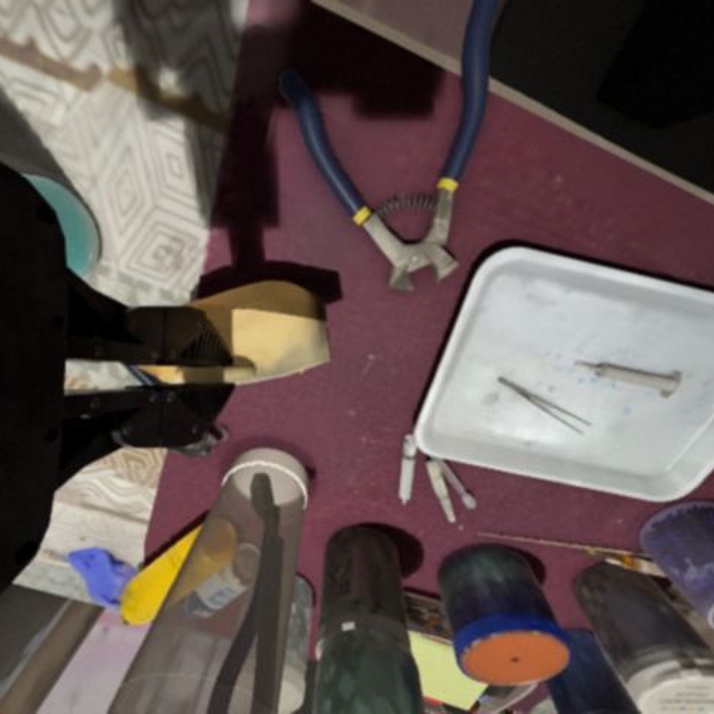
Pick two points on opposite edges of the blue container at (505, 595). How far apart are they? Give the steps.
Real size ≈ 12.2 cm
Opposite edges: (452, 640), (544, 595)
Apparent size = √((544 − 452)² + (640 − 595)²) = 102 px
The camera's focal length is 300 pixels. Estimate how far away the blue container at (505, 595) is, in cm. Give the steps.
Distance = focal length × real size / apparent size = 300 × 12.2 / 102 = 35.9 cm
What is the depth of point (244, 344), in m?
0.195
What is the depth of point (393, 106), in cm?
22.1
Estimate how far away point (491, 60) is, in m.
0.535
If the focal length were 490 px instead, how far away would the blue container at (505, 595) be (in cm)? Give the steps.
Distance = focal length × real size / apparent size = 490 × 12.2 / 102 = 58.6 cm
